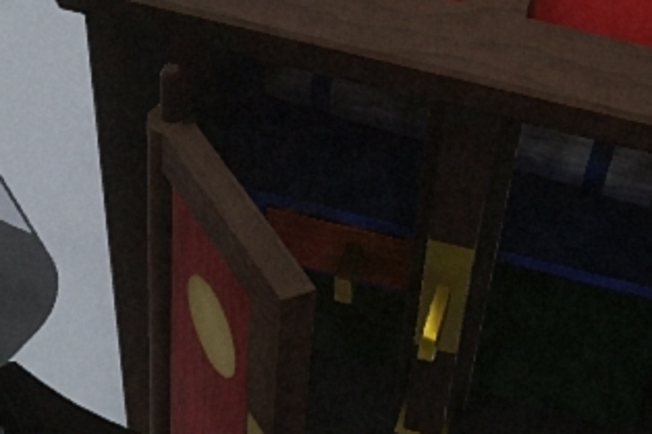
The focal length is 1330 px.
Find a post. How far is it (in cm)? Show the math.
Location: (449, 248)
Edges: (411, 262), (492, 279)
Span in the image = √((492 - 411)² + (279 - 262)²) = 83 px
Real span ≈ 2.2 cm
Distance = focal length · real span / span in the image = 1330 · 2.2 / 83 = 35.3 cm
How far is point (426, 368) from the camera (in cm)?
38.5
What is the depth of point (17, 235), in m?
0.204
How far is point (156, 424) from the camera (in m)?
0.383
